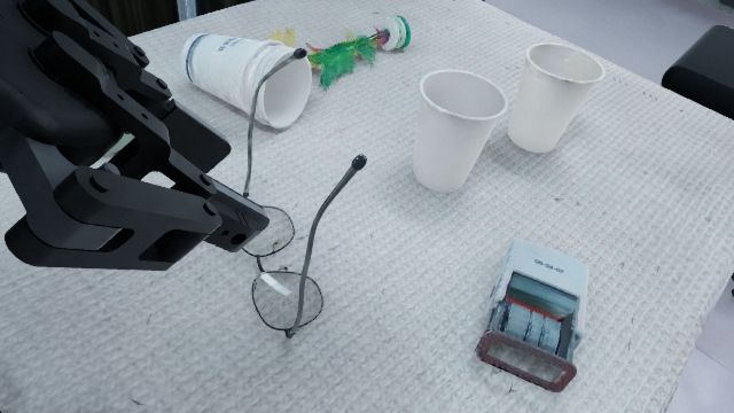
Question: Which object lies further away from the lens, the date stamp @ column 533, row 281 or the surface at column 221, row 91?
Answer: The farther one is the surface at column 221, row 91.

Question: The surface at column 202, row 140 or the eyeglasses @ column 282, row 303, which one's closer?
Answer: Should be the surface at column 202, row 140.

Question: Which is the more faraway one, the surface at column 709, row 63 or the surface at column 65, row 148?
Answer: Probably the surface at column 709, row 63.

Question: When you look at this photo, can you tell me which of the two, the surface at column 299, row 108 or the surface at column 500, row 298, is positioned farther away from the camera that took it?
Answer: The surface at column 299, row 108, by depth.

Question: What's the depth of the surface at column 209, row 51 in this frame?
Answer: Estimated at 50.3 cm.

